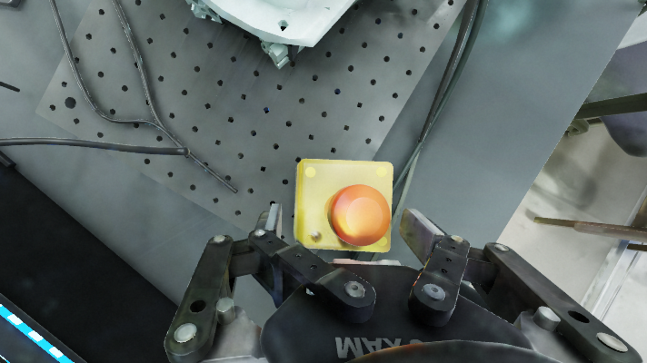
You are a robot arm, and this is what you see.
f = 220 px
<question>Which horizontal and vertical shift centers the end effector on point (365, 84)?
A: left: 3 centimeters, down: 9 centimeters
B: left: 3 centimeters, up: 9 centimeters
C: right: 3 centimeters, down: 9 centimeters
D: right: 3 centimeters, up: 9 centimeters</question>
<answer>D: right: 3 centimeters, up: 9 centimeters</answer>
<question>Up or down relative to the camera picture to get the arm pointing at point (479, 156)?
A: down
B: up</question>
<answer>B: up</answer>
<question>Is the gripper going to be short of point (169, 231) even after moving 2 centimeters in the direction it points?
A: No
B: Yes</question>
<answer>B: Yes</answer>
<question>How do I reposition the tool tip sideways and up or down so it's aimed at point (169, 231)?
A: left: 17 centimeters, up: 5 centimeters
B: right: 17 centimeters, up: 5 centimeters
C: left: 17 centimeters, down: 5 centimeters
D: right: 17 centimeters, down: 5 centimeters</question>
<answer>C: left: 17 centimeters, down: 5 centimeters</answer>
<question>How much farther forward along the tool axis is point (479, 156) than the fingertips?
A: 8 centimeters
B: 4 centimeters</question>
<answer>A: 8 centimeters</answer>
